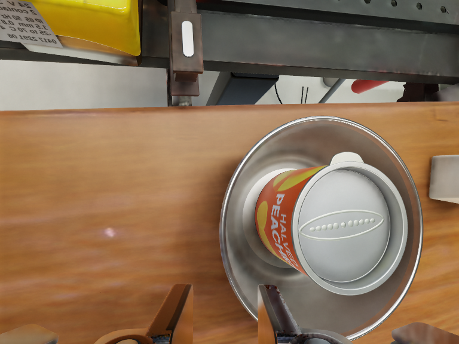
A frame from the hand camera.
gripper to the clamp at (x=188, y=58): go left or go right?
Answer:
left
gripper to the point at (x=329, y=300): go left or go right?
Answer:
right
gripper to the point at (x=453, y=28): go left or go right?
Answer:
right
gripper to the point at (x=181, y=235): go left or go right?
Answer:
left
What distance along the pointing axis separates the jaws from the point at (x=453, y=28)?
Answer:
12.4 centimetres
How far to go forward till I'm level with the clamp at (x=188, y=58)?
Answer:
3.6 centimetres
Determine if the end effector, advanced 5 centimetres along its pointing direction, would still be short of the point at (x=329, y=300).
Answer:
yes
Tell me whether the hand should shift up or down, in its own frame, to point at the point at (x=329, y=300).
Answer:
down
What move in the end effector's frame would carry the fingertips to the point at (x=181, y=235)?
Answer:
left: 2.9 centimetres, up: 1.6 centimetres, forward: 7.5 centimetres
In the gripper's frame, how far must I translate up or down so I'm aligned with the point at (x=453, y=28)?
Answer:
up: 18.8 centimetres
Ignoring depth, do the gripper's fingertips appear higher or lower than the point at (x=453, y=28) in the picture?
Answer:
lower
